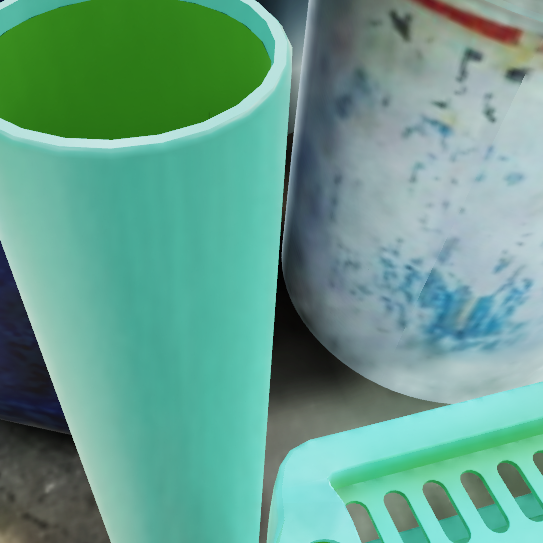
**If I drew a straight line from the green leg at (113, 93) to pixel (283, 514), how long would it be?
(1) 18.6 centimeters
(2) 11.6 centimeters
(3) 29.6 centimeters**
(1)

**Kindly provide the distance between the green shelf at (371, 465) and pixel (390, 293).
(1) 10.0 centimeters
(2) 20.4 centimeters**
(2)

**Which is the closer of the two, the green leg at (113, 93) or the green shelf at (371, 465)?
(1) the green shelf
(2) the green leg**
(2)

